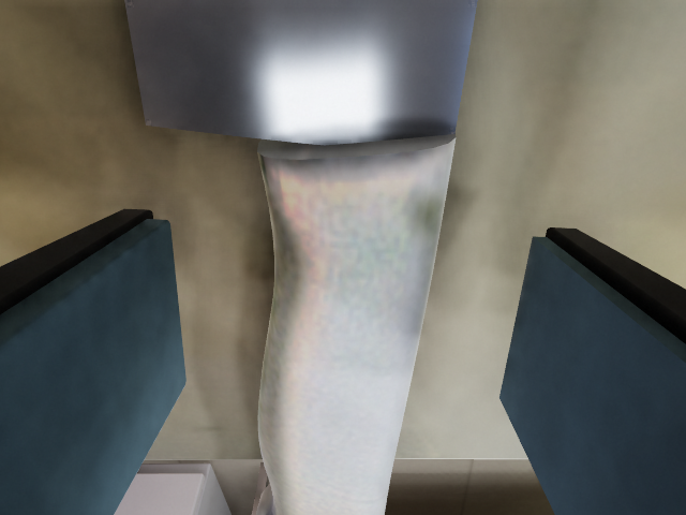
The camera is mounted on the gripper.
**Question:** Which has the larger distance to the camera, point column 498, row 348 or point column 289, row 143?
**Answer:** Point column 498, row 348 is farther.

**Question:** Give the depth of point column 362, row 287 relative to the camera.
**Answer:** Maybe 6.2 cm.

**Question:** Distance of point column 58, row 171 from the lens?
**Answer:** 7.2 cm or so.

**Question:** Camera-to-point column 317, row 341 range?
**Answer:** Looks like 6.8 cm.

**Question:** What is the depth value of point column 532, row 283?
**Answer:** The depth is 6.3 cm.

